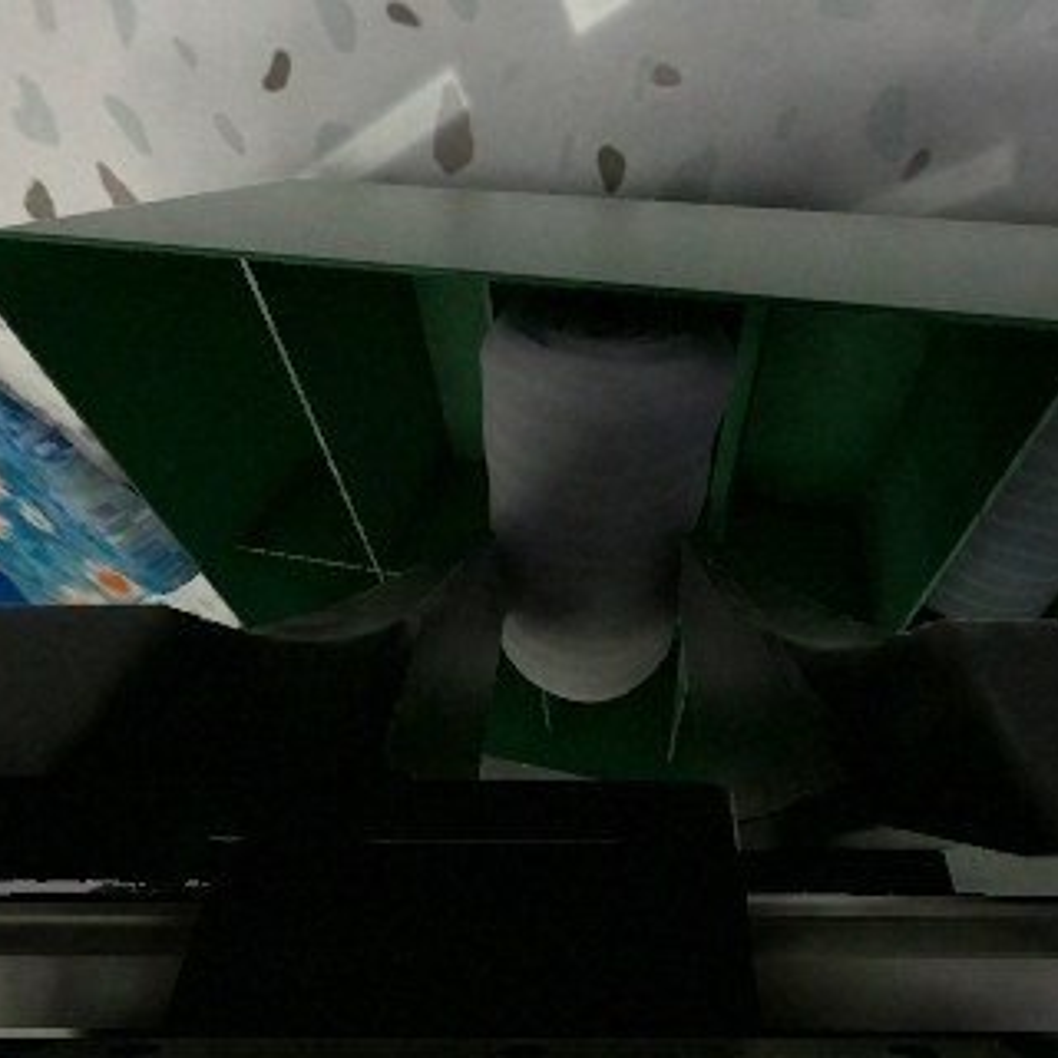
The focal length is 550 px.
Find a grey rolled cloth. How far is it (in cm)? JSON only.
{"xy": [586, 543], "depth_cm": 11.8}
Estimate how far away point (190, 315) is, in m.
0.175
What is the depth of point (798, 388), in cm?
19.4
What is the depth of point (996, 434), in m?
0.130
